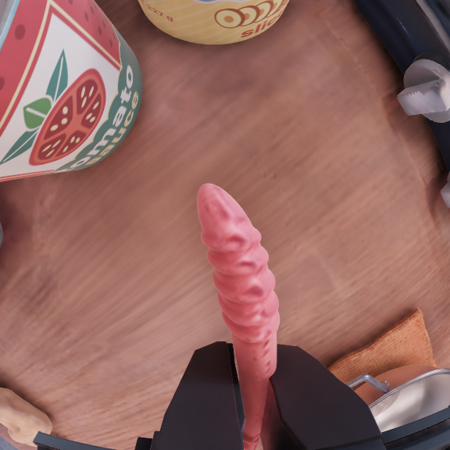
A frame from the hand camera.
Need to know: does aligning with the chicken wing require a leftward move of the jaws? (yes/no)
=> Yes
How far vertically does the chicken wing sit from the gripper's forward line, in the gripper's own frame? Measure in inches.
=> Down 3.9 inches
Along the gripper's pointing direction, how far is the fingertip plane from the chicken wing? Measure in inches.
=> 0.9 inches
